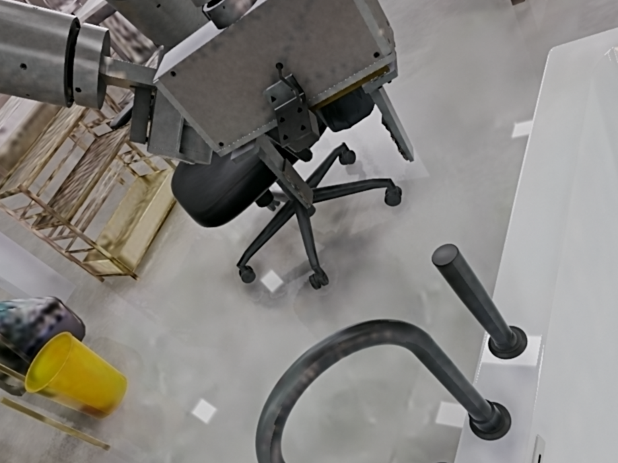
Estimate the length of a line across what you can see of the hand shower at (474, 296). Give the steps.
Actual span ≈ 2.7 cm
Opposite edges: (464, 304), (485, 289)
Span in the image = √((485 - 464)² + (304 - 289)²) = 26 px
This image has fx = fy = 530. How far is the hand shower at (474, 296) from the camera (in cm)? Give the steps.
Distance = focal length · actual span / span in the image = 530 · 2.7 / 26 = 55.0 cm
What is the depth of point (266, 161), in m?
0.471
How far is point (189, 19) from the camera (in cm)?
49.8
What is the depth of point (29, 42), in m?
0.544
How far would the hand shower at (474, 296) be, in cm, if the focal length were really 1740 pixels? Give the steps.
Distance = focal length · actual span / span in the image = 1740 · 2.7 / 26 = 180.7 cm
